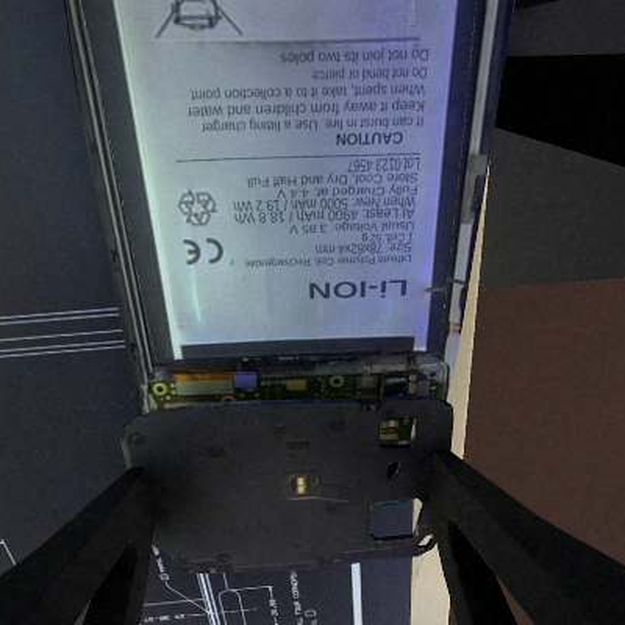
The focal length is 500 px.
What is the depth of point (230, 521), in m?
0.11
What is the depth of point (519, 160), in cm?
59.4
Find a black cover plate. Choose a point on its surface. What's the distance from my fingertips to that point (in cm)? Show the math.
Where the fingertips would meet: pixel (291, 476), depth ≈ 11.0 cm
Black cover plate: pixel (285, 472), depth ≈ 10.5 cm
Ahead = object depth - fingertip depth = 10.5 - 11.0 = -0.5 cm
Right of the fingertips ≈ -0.1 cm
Down from the fingertips ≈ -0.2 cm
Straight-line distance = √(ahead² + right² + down²) = √((-0.5)² + (-0.1)² + (-0.2)²) = 0.5 cm
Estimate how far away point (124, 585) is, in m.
0.09
